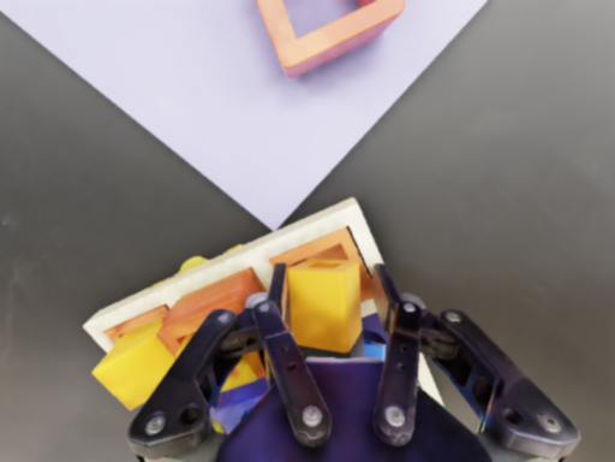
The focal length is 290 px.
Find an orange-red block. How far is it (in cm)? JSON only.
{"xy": [245, 277], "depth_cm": 17.9}
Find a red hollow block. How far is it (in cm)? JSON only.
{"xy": [311, 46], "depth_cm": 12.1}
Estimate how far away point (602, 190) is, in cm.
18.3
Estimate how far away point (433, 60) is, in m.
0.16
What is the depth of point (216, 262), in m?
0.19
